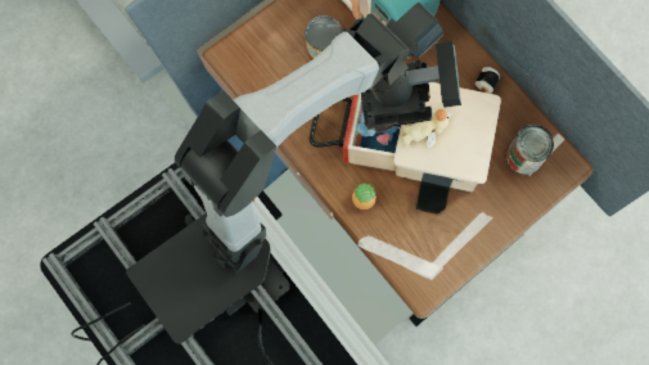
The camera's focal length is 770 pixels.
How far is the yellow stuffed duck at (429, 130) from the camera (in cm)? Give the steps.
True span ≈ 7.8 cm
Edges: (403, 143), (448, 121)
Apparent span = √((448 − 403)² + (143 − 121)²) = 50 px
Depth = focal length × true span / apparent span = 770 × 7.8 / 50 = 120.1 cm
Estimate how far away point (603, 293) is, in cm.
192.6
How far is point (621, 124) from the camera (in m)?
1.15
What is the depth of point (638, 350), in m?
1.89
